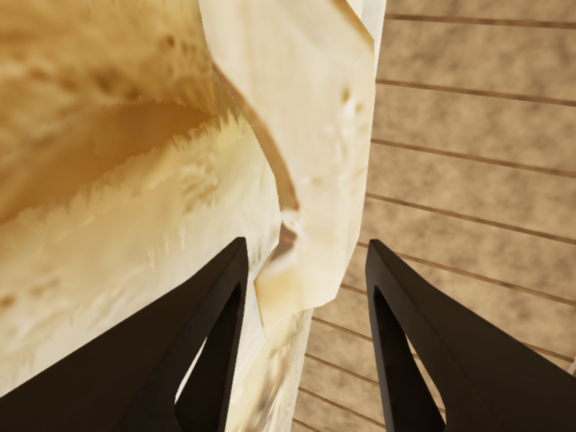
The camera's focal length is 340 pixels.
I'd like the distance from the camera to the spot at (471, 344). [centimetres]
Looking through the camera, the spot at (471, 344) is about 5.6 centimetres away.
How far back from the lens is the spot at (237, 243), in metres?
In this image, the depth of the spot at (237, 243) is roughly 0.104 metres.
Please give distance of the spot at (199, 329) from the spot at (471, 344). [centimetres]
A string stretched from the spot at (199, 329) to the spot at (471, 344) would measure 5.0 centimetres.
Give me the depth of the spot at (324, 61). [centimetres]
The distance from the camera to the spot at (324, 61) is 7.0 centimetres.
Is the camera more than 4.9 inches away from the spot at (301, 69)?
no
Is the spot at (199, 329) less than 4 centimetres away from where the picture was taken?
no
